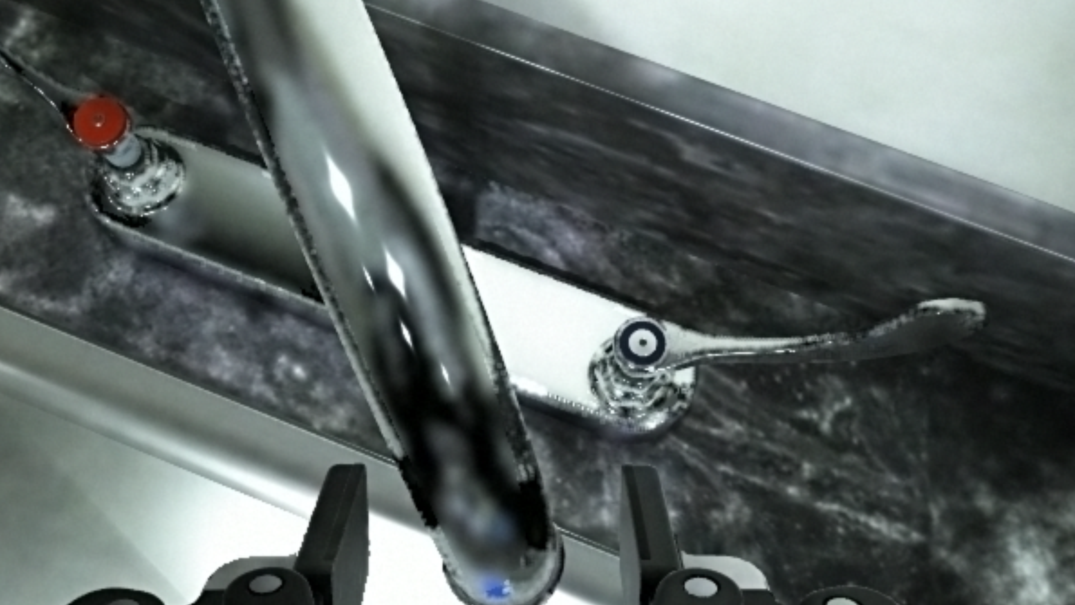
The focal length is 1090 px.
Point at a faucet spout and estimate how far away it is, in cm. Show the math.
Pixel: (308, 4)
Endpoints: (305, 257), (442, 199)
Size in the image = √((442 − 305)² + (257 − 199)²) = 149 px
True size ≈ 1.8 cm
Distance from the camera = focal length × true size / size in the image = 1090 × 1.8 / 149 = 13.2 cm
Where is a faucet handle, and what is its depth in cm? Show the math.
Pixel: (911, 327)
Endpoints: (612, 348), (986, 326)
Size in the image = √((986 − 612)² + (348 − 326)²) = 375 px
True size ≈ 11.5 cm
Distance from the camera = focal length × true size / size in the image = 1090 × 11.5 / 375 = 33.4 cm
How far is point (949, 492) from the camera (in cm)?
41.5
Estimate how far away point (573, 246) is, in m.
0.44
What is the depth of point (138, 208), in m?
0.42
